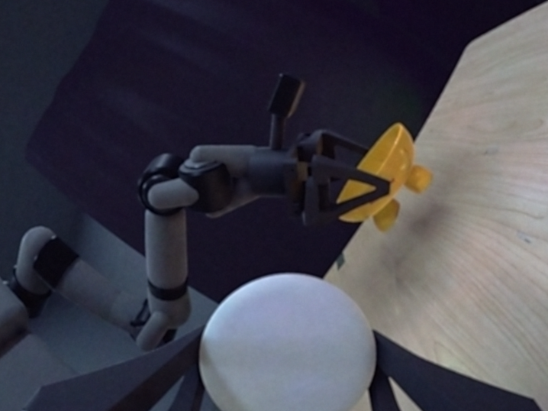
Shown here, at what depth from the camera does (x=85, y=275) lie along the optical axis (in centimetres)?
40.4

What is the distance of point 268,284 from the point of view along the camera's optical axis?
0.094 m

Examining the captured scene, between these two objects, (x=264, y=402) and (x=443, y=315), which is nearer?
(x=264, y=402)

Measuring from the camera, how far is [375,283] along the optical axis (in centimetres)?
32.8

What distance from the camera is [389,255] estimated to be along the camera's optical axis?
1.100ft

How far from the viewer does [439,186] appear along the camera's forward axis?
30.5 cm

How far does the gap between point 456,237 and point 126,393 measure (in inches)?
10.87

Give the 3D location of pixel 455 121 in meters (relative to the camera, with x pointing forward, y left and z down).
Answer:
(0.339, -0.266, -0.126)

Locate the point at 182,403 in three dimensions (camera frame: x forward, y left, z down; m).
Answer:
(0.079, 0.034, 0.071)

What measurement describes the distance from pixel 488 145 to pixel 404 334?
220mm

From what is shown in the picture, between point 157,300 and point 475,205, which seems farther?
point 157,300

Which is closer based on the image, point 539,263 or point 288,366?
point 288,366

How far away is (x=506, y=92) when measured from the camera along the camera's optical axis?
0.235 meters

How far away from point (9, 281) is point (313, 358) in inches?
23.06

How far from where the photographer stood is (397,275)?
292 mm

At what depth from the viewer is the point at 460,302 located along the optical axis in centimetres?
17.9

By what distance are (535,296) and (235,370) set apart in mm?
180
